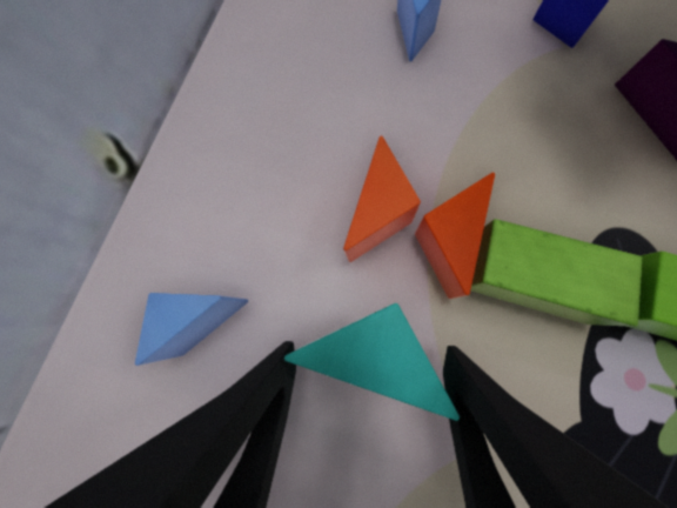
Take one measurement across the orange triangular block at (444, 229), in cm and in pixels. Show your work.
True size ≈ 2.6 cm
Edges: (419, 224), (481, 237)
Size in pixels = sqrt((481 - 419)^2 + (237 - 224)^2) = 63 px
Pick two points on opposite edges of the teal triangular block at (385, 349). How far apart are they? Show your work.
True size ≈ 2.6 cm
Edges: (371, 390), (400, 307)
Size in pixels = sqrt((400 - 371)^2 + (390 - 307)^2) = 88 px
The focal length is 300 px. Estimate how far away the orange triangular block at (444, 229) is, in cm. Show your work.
Depth = focal length * true size / size in pixels = 300 * 2.6 / 63 = 12.4 cm
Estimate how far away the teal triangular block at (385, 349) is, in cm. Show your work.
Depth = focal length * true size / size in pixels = 300 * 2.6 / 88 = 8.9 cm
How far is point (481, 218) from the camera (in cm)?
12.1
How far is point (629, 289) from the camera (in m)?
0.12
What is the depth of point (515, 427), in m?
0.06
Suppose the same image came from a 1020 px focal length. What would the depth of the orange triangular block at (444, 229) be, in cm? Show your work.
Depth = focal length * true size / size in pixels = 1020 * 2.6 / 63 = 42.1 cm
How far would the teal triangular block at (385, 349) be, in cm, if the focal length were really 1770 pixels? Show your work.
Depth = focal length * true size / size in pixels = 1770 * 2.6 / 88 = 52.3 cm
